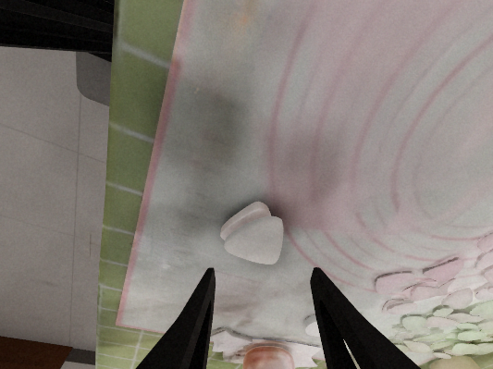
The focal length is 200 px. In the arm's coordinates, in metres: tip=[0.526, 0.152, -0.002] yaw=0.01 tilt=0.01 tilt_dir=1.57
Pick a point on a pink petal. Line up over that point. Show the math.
Pink petal: pixel (388, 287)
Going straight down, the gripper lands at: (261, 245)
Gap right in the picture ≈ 0.119 m
Gap up in the picture ≈ -0.074 m
Picture right, in the arm's axes = (cos(yaw), sin(yaw)) = (cos(0.01), sin(0.01)) = (1.000, 0.010)
Picture up, in the arm's axes = (-sin(yaw), cos(yaw)) = (-0.010, 1.000)
Move = gap right × picture right + gap up × picture up = 0.119 × (1.000, 0.010) + (-0.074) × (-0.010, 1.000) = (0.120, -0.073) m
New position = tip + move = (0.526, 0.152) + (0.120, -0.073) = (0.646, 0.079) m
Length of the move = √(0.120² + (-0.073)²) = 0.140 m
Lined up before the move (within 0.02 m)? 0.140 ≥ 0.02, so no
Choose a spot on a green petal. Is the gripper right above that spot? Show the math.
Green petal: pixel (475, 335)
Going straight down, the gripper lands at: (261, 245)
Gap right in the picture ≈ 0.245 m
Gap up in the picture ≈ -0.158 m
Picture right, in the arm's axes = (cos(yaw), sin(yaw)) = (cos(0.01), sin(0.01)) = (1.000, 0.010)
Picture up, in the arm's axes = (-sin(yaw), cos(yaw)) = (-0.010, 1.000)
Move = gap right × picture right + gap up × picture up = 0.245 × (1.000, 0.010) + (-0.158) × (-0.010, 1.000) = (0.247, -0.156) m
New position = tip + move = (0.526, 0.152) + (0.247, -0.156) = (0.773, -0.004) m
Length of the move = √(0.247² + (-0.156)²) = 0.292 m
Lined up (within 0.02 m)? 0.292 ≥ 0.02, so no
